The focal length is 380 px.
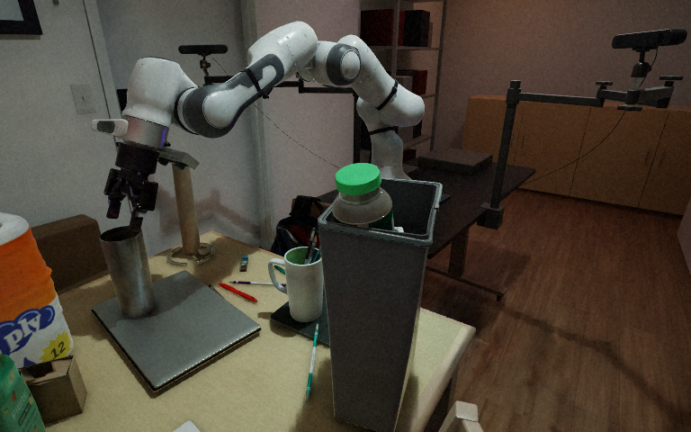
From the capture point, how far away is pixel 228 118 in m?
0.770

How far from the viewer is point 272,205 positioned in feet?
8.662

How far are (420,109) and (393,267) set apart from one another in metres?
0.842

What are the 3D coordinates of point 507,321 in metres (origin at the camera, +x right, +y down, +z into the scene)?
(0.869, 0.566, 2.053)

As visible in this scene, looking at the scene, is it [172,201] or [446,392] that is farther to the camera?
[172,201]

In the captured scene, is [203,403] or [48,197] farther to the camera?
[48,197]

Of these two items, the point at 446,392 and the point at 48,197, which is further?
the point at 48,197

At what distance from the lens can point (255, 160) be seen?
8.326 ft

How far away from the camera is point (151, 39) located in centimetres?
181.9

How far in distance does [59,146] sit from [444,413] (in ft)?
5.521

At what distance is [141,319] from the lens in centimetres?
84.9

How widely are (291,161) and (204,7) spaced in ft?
3.485

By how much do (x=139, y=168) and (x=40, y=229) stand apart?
1.075 metres

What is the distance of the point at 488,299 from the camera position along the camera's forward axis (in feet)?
7.350

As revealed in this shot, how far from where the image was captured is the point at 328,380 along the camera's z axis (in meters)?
0.721

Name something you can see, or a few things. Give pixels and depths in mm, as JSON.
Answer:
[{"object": "grey laptop", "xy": [163, 337], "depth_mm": 793}, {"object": "cardboard tube", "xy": [192, 228], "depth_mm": 1113}, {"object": "white mug", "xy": [307, 290], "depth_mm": 815}, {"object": "steel tumbler", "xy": [128, 246], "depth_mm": 792}, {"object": "dark flat box", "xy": [459, 162], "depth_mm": 1909}, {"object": "dark grey bin", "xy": [386, 330], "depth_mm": 536}]

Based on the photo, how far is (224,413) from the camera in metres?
0.653

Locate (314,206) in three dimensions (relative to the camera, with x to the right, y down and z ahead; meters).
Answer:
(-0.105, -0.032, 1.299)
